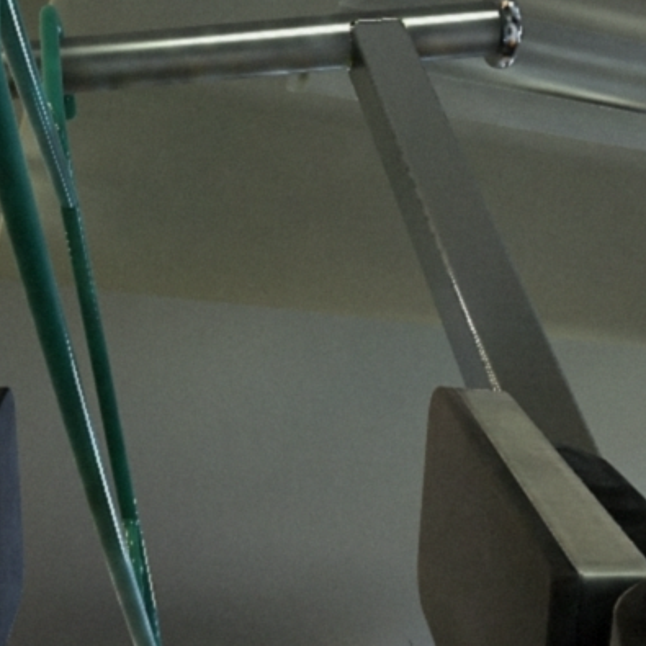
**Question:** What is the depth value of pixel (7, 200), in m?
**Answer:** 0.246 meters.

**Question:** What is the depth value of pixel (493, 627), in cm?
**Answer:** 7.7 centimeters.

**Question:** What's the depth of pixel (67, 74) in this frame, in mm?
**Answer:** 462 millimeters.

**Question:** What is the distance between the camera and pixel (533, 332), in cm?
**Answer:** 37.1 centimeters.

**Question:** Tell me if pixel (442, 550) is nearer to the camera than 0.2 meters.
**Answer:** Yes.

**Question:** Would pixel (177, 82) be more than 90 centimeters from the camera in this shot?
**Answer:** No.

